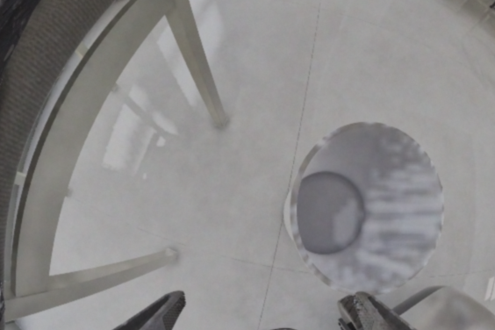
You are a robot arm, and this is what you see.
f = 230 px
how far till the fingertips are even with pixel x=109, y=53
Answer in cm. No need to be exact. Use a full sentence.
Pixel x=109, y=53 lies ahead of the gripper tips, along the gripper axis, by 4 cm.
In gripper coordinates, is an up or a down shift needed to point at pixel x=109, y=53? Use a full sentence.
For pointing at pixel x=109, y=53, the required vertical shift in the gripper's frame is up.
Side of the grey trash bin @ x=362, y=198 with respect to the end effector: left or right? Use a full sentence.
To line up with the grey trash bin @ x=362, y=198, the gripper must shift right.
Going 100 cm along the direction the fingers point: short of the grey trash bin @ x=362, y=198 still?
No
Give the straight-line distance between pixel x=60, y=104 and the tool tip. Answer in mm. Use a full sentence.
From the end effector fingertips to pixel x=60, y=104 it is 189 mm.
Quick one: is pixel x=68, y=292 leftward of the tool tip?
Yes
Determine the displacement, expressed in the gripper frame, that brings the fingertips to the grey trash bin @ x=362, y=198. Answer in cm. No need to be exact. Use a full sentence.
The TCP reaches the grey trash bin @ x=362, y=198 after a tool-frame translation of 20 cm to the right, 3 cm down and 39 cm forward.
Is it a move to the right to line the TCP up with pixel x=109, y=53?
No
